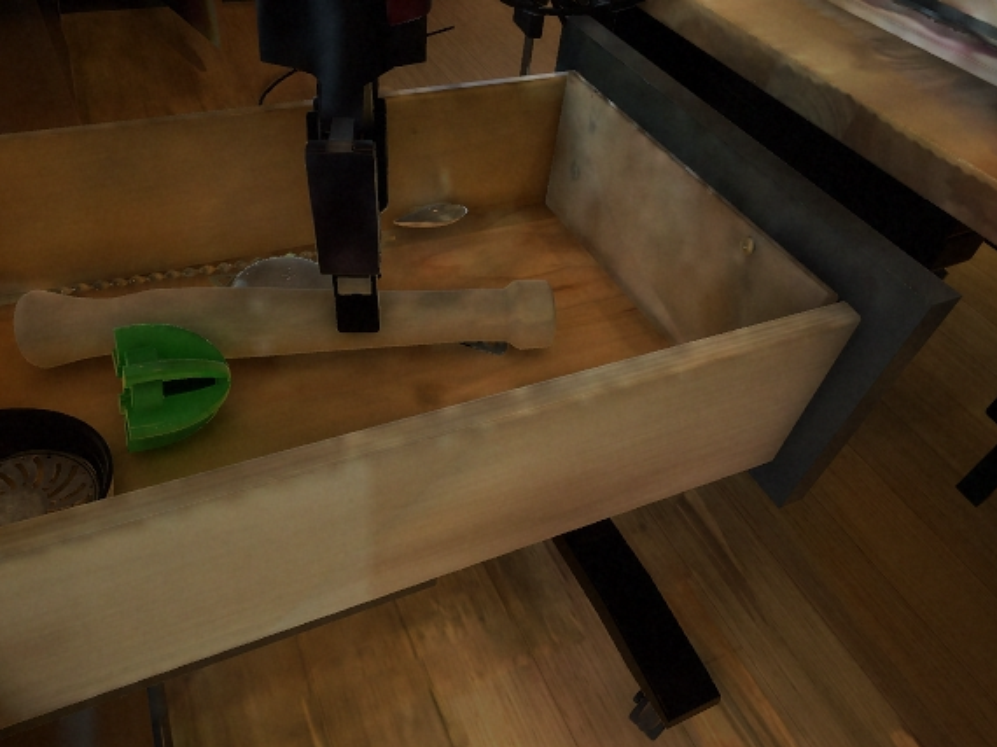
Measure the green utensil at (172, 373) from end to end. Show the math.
Physical size: about 5.8 cm
Endpoints: (166, 323), (180, 438)
Apparent size = sqrt((180 - 166)^2 + (438 - 323)^2) = 116 px
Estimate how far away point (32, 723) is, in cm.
28.1
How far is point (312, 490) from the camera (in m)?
0.24
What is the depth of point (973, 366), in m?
1.36
